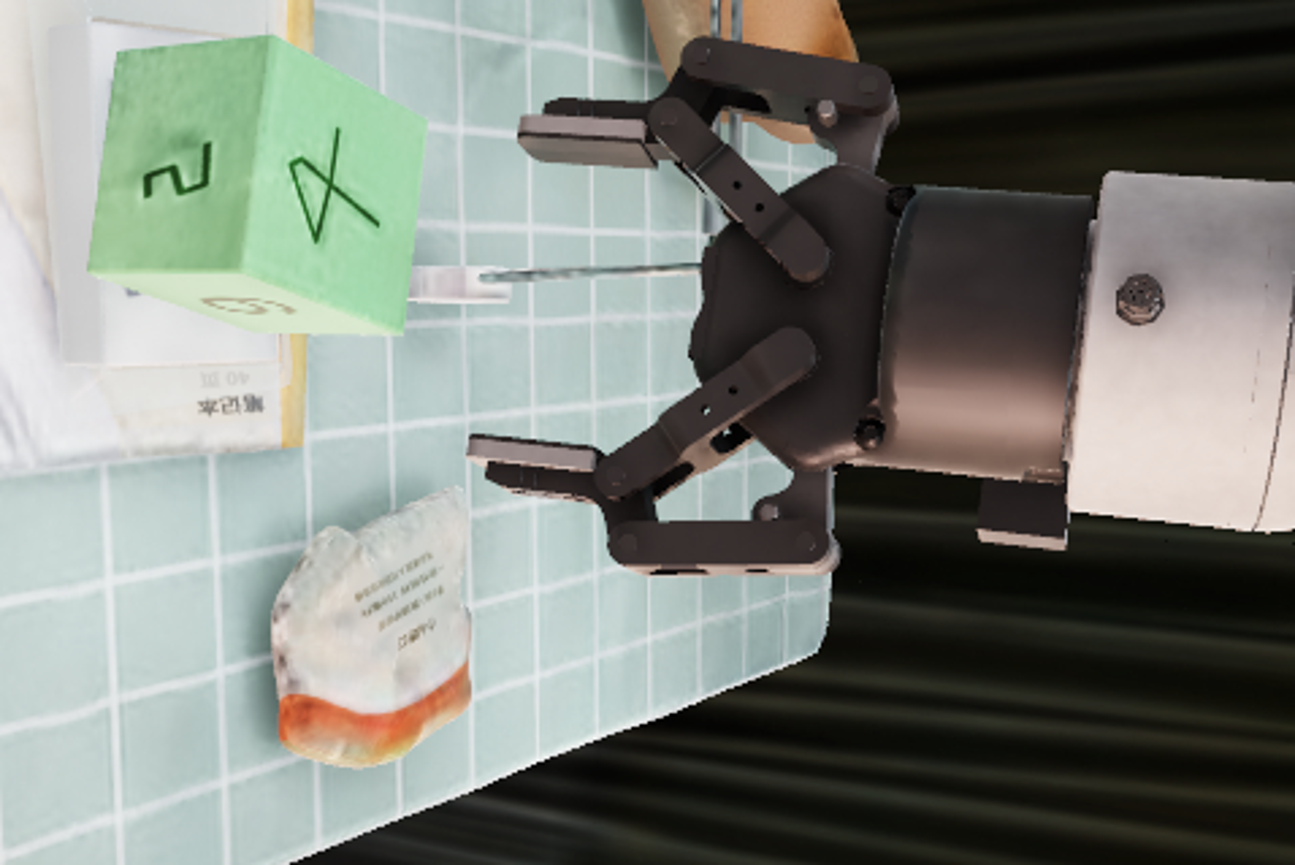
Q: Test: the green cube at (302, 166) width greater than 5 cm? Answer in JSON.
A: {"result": true}
